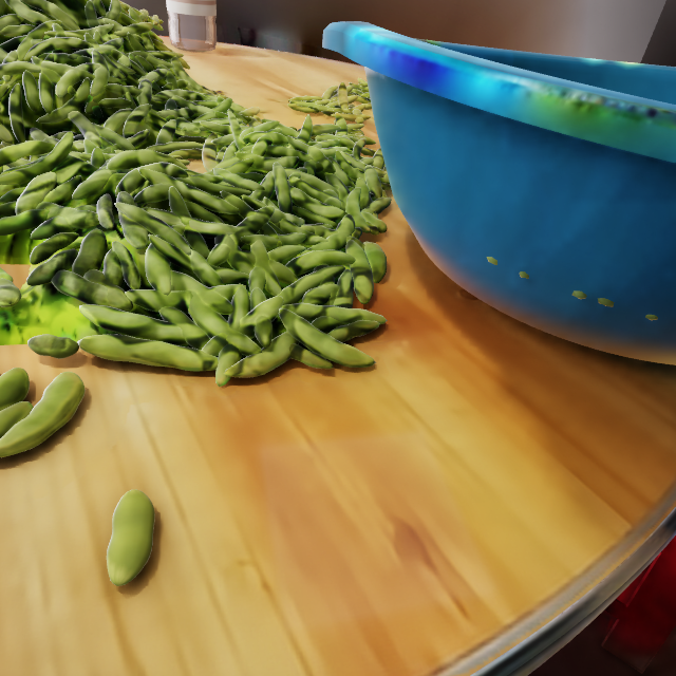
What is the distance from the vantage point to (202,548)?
0.163m

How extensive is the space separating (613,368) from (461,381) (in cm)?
8.9

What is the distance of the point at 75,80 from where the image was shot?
1.396 feet

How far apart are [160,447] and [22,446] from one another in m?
0.046

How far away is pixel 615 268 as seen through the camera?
0.207 m

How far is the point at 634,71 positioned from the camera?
435 mm

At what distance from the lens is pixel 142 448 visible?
0.192 meters

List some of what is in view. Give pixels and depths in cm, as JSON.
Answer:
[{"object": "loose edamame pod", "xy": [68, 393], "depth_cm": 20.1}, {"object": "green edamame pod", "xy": [135, 517], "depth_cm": 16.1}]

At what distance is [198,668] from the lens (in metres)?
0.136

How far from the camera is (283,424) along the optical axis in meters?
0.210

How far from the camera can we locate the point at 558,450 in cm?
21.6

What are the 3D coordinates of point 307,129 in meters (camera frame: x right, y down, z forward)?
(-0.026, -0.182, 0.442)

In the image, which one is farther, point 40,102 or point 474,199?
point 40,102

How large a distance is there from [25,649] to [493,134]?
8.98 inches

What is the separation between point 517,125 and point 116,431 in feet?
0.633

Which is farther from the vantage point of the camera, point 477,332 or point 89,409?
point 477,332

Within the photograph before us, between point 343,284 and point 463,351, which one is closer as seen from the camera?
point 463,351

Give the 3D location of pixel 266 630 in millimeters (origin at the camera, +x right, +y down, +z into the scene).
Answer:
(-21, 84, 146)
